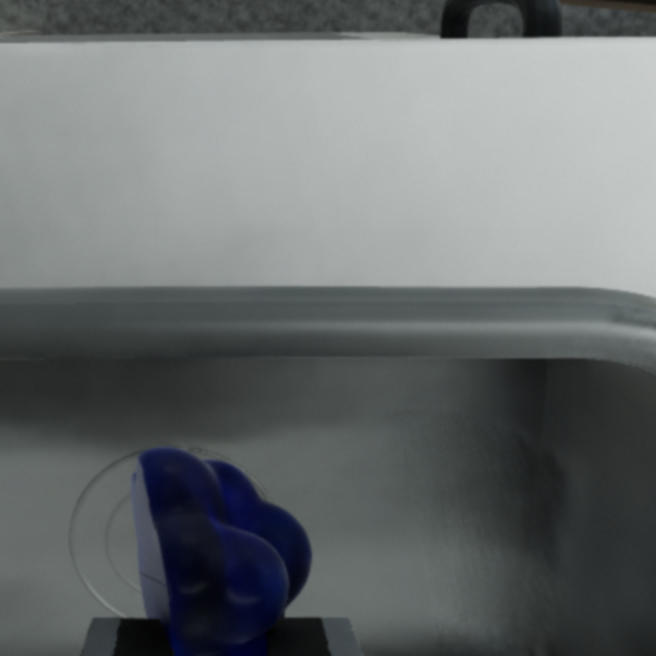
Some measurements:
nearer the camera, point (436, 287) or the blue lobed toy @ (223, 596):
the blue lobed toy @ (223, 596)
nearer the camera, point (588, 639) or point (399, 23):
point (588, 639)
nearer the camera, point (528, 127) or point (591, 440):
point (528, 127)
